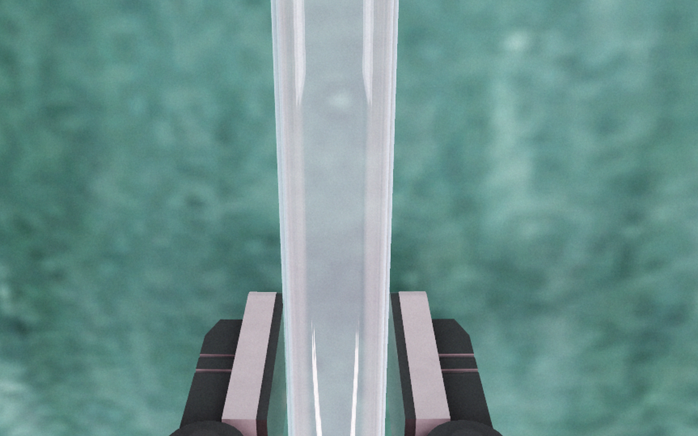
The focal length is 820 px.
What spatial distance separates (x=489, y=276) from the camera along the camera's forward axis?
0.18 metres

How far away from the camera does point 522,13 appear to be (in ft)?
0.50

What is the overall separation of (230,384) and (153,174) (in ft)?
0.19

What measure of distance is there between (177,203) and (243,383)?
55mm

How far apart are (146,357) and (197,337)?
1.3 cm

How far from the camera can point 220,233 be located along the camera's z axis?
0.17 meters

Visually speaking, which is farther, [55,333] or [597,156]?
[55,333]

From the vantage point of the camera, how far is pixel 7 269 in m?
0.18

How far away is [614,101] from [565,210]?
0.03 metres

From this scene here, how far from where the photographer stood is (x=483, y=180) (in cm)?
16.8

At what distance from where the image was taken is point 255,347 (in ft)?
0.45

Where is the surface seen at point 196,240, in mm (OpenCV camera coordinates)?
(-32, 5, 175)

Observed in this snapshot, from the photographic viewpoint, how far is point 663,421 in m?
0.20

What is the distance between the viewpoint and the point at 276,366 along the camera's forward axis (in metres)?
0.13

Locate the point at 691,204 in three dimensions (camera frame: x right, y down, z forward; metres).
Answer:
(0.071, -0.003, 0.171)
